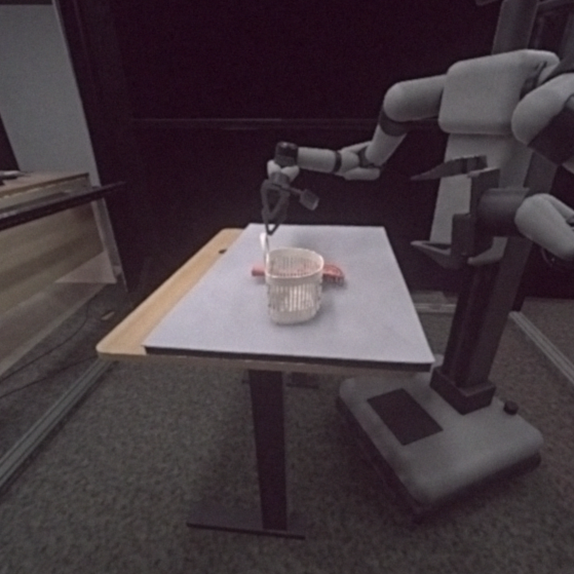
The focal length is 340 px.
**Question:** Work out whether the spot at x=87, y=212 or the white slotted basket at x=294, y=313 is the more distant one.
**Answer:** spot at x=87, y=212

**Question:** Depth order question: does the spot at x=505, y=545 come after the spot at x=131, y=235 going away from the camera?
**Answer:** No.

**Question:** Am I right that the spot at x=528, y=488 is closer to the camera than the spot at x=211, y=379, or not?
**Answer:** Yes.

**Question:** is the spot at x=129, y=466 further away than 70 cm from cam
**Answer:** Yes.

